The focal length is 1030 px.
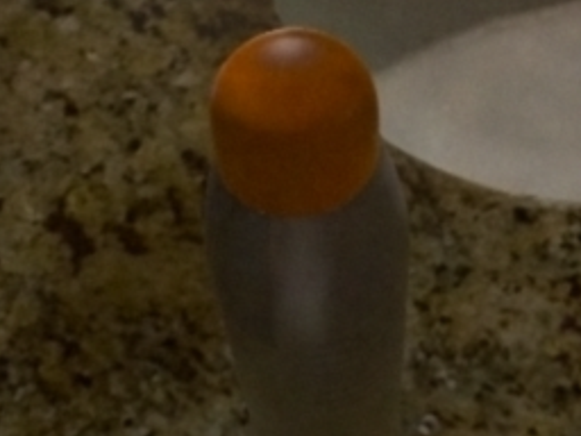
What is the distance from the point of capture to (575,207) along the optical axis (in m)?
0.423

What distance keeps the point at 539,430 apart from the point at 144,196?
7.29 inches

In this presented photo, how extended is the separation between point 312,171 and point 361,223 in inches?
1.01

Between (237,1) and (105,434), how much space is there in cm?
21.7

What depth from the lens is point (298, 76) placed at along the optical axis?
210 millimetres

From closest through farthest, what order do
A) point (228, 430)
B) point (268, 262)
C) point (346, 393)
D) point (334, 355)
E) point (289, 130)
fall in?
1. point (289, 130)
2. point (268, 262)
3. point (334, 355)
4. point (346, 393)
5. point (228, 430)

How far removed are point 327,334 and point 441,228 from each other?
0.176 m

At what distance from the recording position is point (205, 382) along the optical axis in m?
0.391

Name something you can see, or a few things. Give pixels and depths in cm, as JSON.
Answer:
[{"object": "silver-grey bottle", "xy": [302, 294], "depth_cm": 24.0}]

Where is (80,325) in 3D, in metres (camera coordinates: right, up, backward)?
(-0.084, -0.043, -0.406)

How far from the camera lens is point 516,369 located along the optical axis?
38.8cm

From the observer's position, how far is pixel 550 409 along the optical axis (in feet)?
1.243

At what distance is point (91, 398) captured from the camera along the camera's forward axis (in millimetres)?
390

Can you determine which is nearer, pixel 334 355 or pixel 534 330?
pixel 334 355

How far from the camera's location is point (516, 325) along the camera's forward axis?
0.397m

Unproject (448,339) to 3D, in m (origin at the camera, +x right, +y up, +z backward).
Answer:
(0.060, -0.046, -0.395)

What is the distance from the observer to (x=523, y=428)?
0.376m
